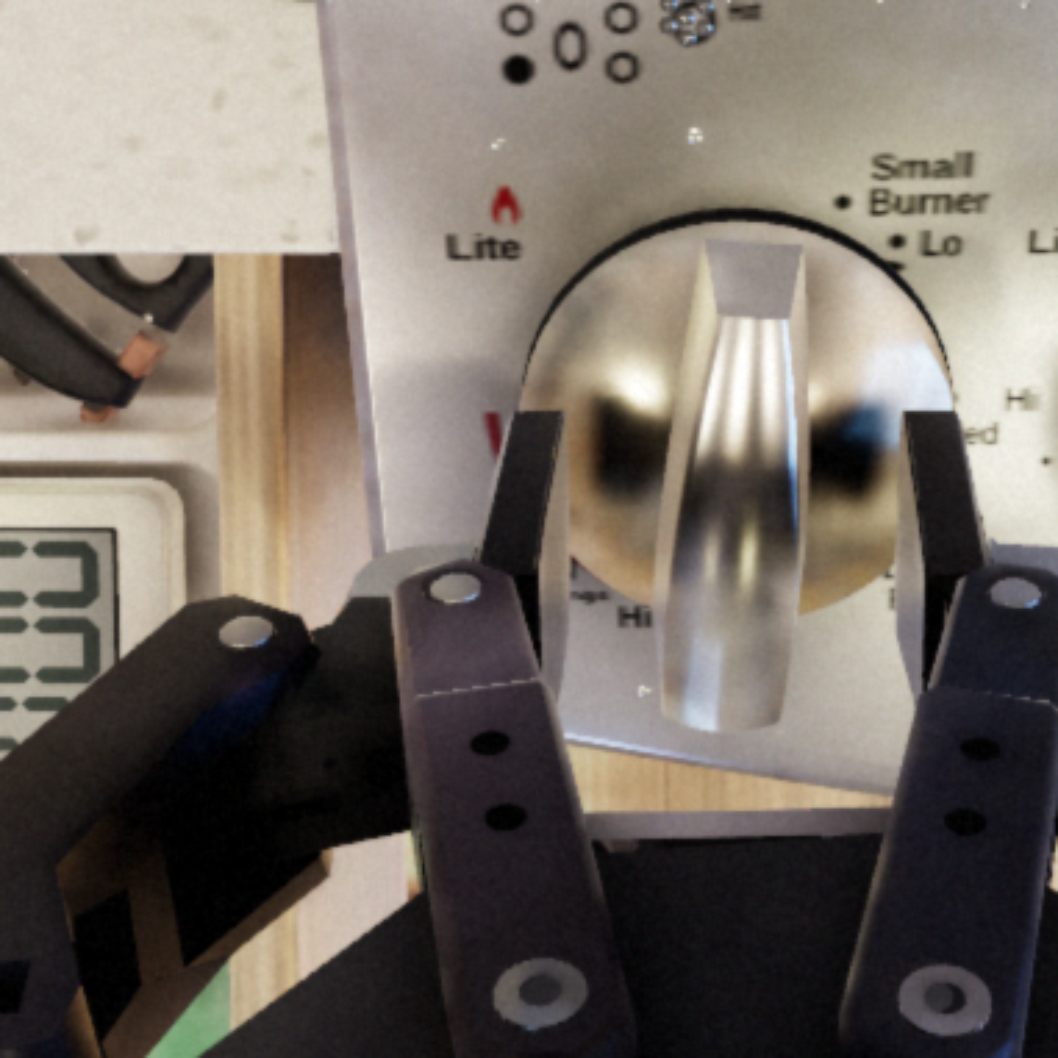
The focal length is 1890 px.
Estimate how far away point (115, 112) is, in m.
0.248
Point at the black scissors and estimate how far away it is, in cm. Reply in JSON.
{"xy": [98, 370], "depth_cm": 36.6}
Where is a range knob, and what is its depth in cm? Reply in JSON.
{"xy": [770, 401], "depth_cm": 19.9}
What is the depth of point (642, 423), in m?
0.218
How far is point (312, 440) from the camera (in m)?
0.339
